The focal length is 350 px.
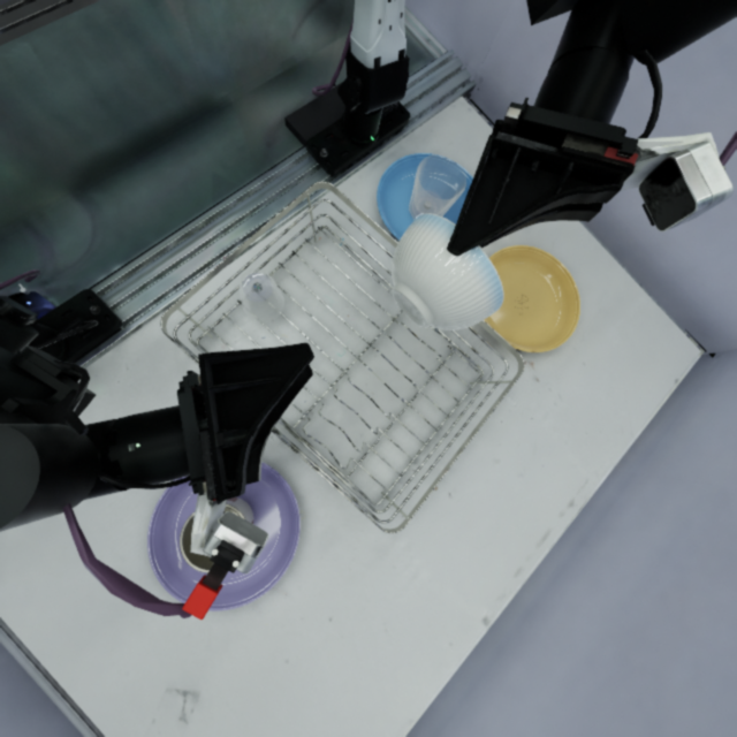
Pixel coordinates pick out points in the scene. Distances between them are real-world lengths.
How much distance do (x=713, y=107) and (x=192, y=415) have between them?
0.759 metres

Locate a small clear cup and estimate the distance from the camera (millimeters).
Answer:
(256, 291), 466 millimeters

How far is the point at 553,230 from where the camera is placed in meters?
0.672

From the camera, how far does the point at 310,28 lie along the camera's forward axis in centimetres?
65.8

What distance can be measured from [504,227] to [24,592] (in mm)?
696

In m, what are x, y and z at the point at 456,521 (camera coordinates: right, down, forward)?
(0.138, 0.239, 0.546)

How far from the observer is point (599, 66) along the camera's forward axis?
243 millimetres

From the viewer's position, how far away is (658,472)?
0.571 meters

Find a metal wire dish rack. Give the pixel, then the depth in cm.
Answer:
(275,220), 47.5 cm

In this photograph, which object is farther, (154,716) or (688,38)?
(154,716)

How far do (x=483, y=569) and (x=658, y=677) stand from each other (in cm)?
21.5

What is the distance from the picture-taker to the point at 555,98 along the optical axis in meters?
0.252

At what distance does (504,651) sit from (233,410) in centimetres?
55.9

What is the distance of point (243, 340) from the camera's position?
21.45 inches

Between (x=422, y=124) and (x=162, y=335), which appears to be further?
(x=422, y=124)

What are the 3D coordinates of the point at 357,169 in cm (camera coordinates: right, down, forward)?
(-2.0, -35.7, 62.6)

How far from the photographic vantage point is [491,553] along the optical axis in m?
0.545

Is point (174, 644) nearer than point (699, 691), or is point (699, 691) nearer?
point (699, 691)

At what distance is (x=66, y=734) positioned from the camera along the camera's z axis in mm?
438
